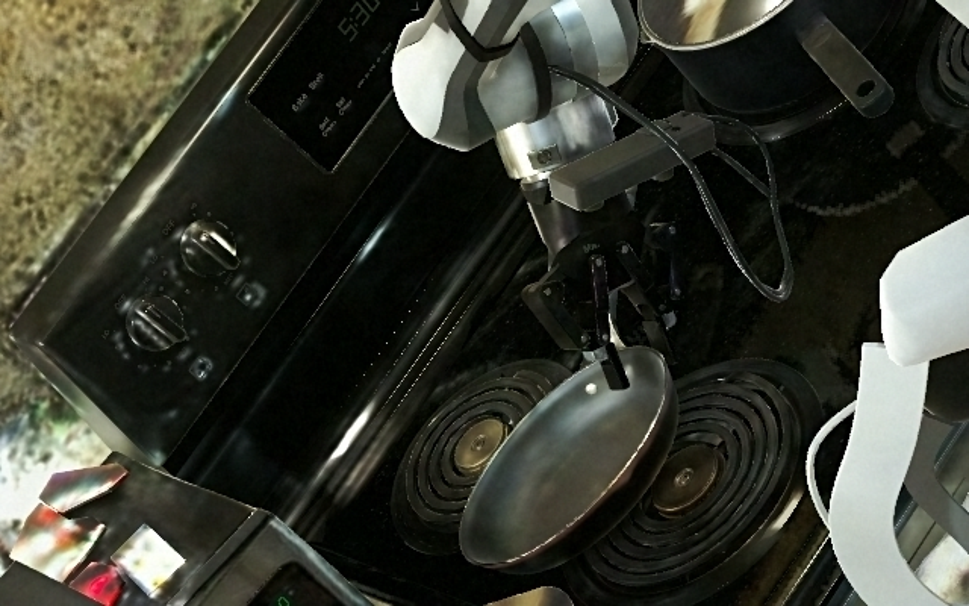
The distance of the stove knob at (214, 252) from the grey frying pan at (567, 497) is about 1ft.
The stove knob at (214, 252) appears at a camera distance of 10ft.
